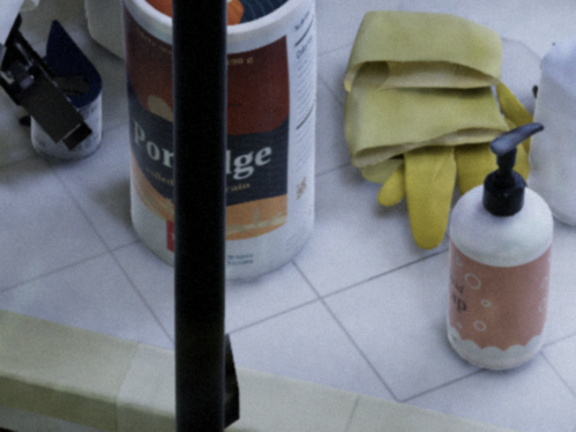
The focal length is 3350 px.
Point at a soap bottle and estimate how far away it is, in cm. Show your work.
Position in the image: (516, 287)
Edges: (449, 256), (551, 259)
Size in pixels = sqrt((551 - 449)^2 + (259 - 256)^2) = 102 px
Actual size: about 6.7 cm
Distance from the camera = focal length * actual size / size in pixels = 3350 * 6.7 / 102 = 220.0 cm
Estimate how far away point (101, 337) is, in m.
2.265
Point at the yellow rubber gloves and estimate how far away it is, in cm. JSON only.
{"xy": [397, 74], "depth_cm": 239.7}
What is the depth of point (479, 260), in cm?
216.9
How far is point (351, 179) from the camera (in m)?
2.373
